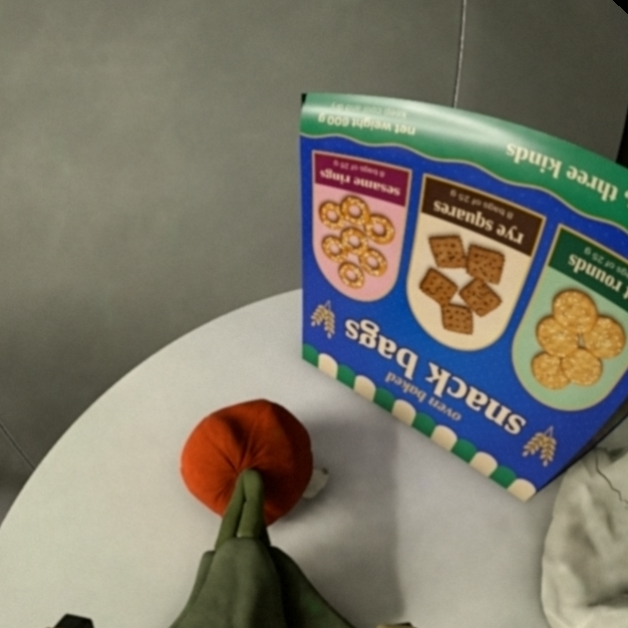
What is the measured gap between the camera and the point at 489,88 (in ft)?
2.114

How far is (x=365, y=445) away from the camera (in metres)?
0.261

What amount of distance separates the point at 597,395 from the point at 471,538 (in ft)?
0.418

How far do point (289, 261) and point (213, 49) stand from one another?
0.393 meters

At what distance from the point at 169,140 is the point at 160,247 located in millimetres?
171

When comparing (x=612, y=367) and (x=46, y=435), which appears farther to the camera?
(x=46, y=435)

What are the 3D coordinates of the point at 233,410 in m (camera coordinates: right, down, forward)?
(-0.047, 0.056, 0.204)

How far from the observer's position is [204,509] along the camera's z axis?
0.663ft

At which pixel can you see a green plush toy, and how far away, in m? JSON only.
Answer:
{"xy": [273, 625], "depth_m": 0.118}

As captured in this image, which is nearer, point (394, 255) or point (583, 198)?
point (583, 198)

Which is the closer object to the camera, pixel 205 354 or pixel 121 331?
pixel 205 354

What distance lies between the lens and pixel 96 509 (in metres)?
0.186

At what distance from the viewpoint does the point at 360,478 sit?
0.237m

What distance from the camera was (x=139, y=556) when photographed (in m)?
0.166

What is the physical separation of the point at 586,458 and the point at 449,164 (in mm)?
241

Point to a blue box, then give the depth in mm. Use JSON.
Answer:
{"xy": [579, 272], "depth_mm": 150}

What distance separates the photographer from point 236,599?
0.119 meters

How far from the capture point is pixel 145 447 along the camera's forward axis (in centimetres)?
23.4

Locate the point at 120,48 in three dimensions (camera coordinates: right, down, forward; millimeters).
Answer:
(-227, -374, 356)
